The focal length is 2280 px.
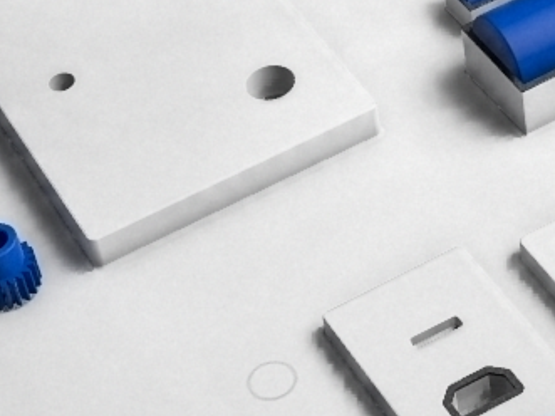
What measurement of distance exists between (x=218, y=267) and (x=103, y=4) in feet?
0.417

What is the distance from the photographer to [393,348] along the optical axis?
2.239 feet

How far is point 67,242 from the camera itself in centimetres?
74.5

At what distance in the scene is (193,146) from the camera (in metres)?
0.748

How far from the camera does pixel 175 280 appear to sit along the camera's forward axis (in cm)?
72.6

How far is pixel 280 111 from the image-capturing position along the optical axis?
75.3 cm

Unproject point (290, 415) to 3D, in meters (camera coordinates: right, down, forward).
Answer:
(0.004, 0.061, 0.681)

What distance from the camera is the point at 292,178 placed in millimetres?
750

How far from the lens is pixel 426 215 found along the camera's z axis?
72.9cm

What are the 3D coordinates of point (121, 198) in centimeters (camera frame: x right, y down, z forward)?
(-5.0, -0.3, 73.6)

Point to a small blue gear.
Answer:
(15, 272)

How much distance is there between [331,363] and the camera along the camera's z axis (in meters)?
0.693
